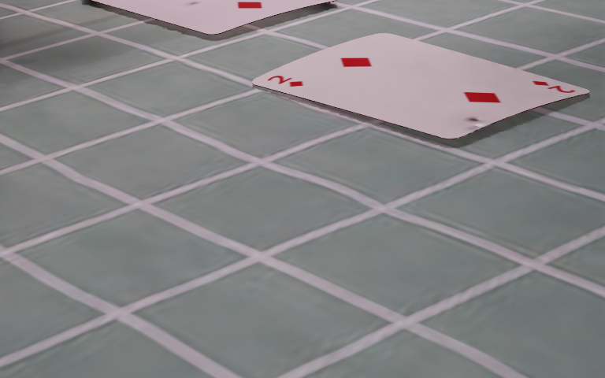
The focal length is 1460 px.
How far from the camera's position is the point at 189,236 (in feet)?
1.10

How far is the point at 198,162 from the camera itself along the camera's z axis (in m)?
0.38

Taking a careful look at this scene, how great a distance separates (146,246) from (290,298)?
0.149ft

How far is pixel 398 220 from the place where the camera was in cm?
33.7

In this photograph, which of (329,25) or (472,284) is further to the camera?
(329,25)

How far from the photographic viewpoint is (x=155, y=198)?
1.181ft

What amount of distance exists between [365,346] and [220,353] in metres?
0.03

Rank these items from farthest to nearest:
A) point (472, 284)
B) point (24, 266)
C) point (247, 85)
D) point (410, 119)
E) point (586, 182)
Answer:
point (247, 85) > point (410, 119) > point (586, 182) > point (24, 266) > point (472, 284)

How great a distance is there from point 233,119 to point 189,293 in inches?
4.37

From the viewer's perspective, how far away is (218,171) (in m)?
0.38

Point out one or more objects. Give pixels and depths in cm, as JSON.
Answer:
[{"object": "flat rectangle", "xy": [450, 97], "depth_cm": 40.6}]

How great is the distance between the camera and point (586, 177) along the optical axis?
354 mm

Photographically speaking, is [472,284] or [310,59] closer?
[472,284]

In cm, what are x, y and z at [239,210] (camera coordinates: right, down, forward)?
(-1.5, 0.5, 34.9)

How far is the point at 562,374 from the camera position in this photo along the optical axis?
26.7 centimetres

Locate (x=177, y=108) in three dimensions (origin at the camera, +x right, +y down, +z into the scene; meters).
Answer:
(-0.036, -0.023, 0.424)

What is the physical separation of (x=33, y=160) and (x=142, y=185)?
4.0 centimetres

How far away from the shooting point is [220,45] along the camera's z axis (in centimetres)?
48.2
